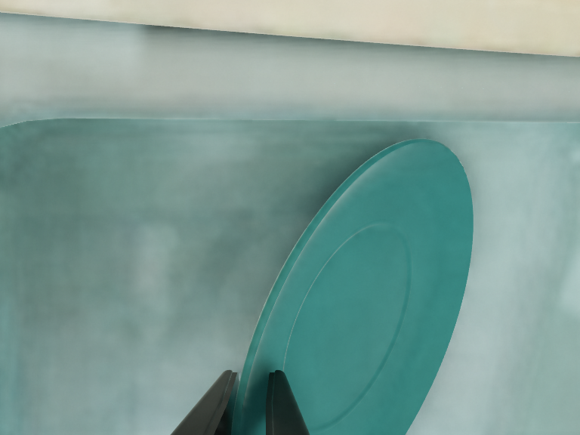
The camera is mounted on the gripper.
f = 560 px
> Which of pixel column 66, row 82 or pixel column 165, row 276 is the shorter distance from the camera?
Pixel column 66, row 82 is the nearer one.
> depth of pixel column 481, row 297
Report lengths in mm.
Roughly 178 mm from the viewpoint.
> What is the true 3D distance from pixel column 149, row 140 to pixel column 481, row 297, in mm?
Best guess: 114 mm.
> farther from camera: pixel column 524, row 38 or pixel column 149, row 140?
Pixel column 149, row 140 is more distant.
> Give me the depth of pixel column 120, row 306. Report lengths in mm.
Approximately 139 mm.
> Distance between pixel column 46, row 61 and pixel column 66, row 82 please
Report lengths in mm.
approx 3 mm
> Pixel column 46, row 61: less than 120 mm from camera? Reply YES or NO.
YES
